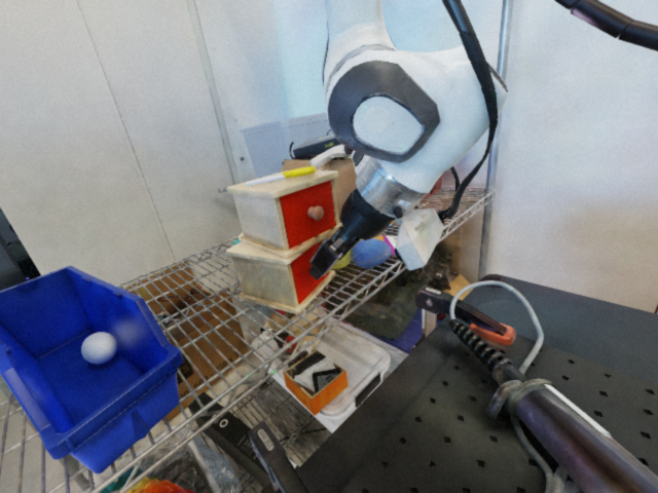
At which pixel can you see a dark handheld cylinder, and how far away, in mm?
[597, 469], 188 mm

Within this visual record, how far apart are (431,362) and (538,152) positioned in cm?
94.8

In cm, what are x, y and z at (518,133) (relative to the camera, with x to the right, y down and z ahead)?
(61.1, -37.2, 98.2)

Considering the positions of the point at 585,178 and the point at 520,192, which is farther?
the point at 520,192

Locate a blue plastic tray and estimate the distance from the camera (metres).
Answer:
[58, 382], 0.392 metres

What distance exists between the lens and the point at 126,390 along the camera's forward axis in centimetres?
27.3

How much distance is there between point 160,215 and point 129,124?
15.77 inches

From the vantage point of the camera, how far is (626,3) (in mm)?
751

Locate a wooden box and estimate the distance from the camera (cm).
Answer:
[276,215], 43.3 cm

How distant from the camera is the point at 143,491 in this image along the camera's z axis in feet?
1.861

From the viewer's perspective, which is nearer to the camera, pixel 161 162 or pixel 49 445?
pixel 49 445

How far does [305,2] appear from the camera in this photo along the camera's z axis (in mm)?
1301

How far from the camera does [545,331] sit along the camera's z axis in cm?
35.8

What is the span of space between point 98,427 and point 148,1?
153.9cm

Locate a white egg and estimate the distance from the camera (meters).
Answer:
(98,349), 0.394 meters

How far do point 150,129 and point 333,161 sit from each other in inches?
37.28

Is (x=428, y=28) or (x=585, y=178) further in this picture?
(x=428, y=28)

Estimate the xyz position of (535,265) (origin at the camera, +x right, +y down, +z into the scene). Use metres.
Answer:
(0.742, 0.069, 1.102)

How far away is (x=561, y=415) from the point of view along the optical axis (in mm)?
216

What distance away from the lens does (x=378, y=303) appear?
3.425 feet

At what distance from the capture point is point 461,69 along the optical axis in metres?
0.272
